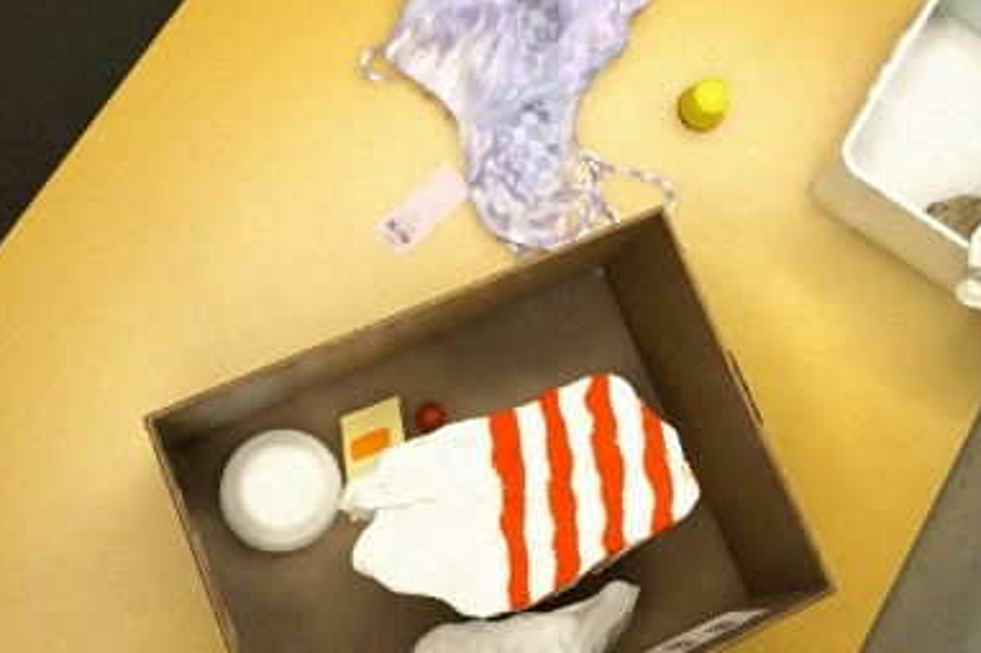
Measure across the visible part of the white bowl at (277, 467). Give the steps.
Actual span: about 10.7 cm
Opposite edges: (281, 430), (281, 549)
Span in pixels = 549 - 430 = 119 px
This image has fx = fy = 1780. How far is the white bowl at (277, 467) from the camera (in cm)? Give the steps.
Depth = focal length * actual span / span in pixels = 1780 * 10.7 / 119 = 160.1 cm
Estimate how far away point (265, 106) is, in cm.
176.8
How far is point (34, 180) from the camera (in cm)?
243.3
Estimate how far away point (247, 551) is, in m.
1.644
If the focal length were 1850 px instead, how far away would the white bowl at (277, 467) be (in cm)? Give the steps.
Depth = focal length * actual span / span in pixels = 1850 * 10.7 / 119 = 166.3 cm
